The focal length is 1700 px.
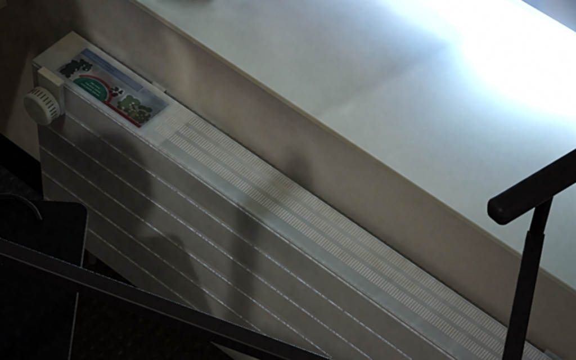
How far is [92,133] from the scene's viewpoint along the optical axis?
9.878 ft

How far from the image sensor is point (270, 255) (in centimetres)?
284.0

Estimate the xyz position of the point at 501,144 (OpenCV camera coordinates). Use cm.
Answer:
(34.3, -5.7, 272.8)

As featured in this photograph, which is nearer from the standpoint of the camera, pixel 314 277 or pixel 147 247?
pixel 314 277

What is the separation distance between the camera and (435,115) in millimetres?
2761

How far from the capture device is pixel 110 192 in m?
3.097

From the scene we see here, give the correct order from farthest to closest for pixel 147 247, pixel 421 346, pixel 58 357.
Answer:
pixel 147 247 → pixel 421 346 → pixel 58 357

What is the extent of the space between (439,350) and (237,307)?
497 millimetres

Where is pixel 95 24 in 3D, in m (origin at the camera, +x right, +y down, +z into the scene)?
(-0.345, -0.278, 3.036)

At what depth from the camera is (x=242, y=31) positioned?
2863 millimetres

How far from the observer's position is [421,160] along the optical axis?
269.7cm

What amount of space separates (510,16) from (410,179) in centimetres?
42.0

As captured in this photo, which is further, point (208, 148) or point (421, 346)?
point (208, 148)

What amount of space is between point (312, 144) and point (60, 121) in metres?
0.529

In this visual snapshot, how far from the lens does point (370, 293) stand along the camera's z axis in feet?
8.904

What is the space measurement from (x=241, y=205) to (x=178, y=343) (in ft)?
2.071

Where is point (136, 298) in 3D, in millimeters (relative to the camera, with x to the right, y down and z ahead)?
(-176, 138, 1980)

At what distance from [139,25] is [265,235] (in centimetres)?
44.0

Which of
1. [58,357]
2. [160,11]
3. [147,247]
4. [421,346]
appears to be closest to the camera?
[58,357]

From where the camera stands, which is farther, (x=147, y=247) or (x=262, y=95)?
(x=147, y=247)

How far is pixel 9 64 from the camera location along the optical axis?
10.982ft

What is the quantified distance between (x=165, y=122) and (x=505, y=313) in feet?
2.222

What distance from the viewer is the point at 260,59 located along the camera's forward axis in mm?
2822
